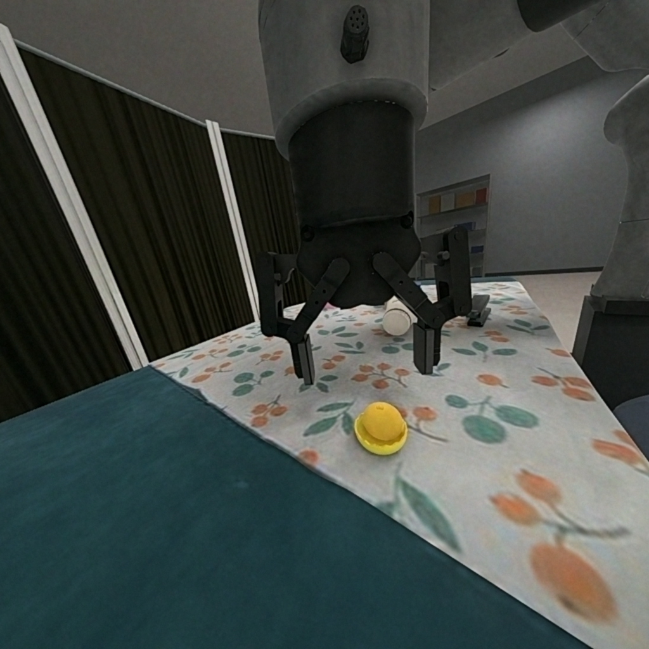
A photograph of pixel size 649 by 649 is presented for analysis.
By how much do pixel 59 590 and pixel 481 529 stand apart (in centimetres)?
26.9

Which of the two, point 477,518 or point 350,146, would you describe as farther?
point 477,518

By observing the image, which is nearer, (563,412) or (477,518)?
(477,518)

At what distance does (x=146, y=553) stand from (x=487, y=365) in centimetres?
39.4

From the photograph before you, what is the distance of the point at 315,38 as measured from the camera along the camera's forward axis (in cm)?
8.8

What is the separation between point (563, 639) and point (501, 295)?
0.682 meters

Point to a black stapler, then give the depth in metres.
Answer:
(475, 315), 0.420 metres

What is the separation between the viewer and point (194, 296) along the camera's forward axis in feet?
2.835

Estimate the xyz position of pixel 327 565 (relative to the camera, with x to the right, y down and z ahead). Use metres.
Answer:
(0.002, 0.146, 0.130)

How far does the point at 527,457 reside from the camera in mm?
171

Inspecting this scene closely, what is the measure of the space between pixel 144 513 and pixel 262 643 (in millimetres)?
134

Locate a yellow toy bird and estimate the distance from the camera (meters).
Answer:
(388, 419), 0.188 meters

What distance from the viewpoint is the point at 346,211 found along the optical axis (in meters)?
0.110

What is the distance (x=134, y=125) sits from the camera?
2.258ft

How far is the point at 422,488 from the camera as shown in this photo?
0.528 ft

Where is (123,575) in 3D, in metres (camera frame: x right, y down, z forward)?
(-0.130, 0.163, 0.139)

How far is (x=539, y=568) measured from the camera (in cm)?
11.5

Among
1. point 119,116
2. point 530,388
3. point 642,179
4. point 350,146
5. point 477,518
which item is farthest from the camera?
point 119,116

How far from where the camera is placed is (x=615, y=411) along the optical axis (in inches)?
15.31
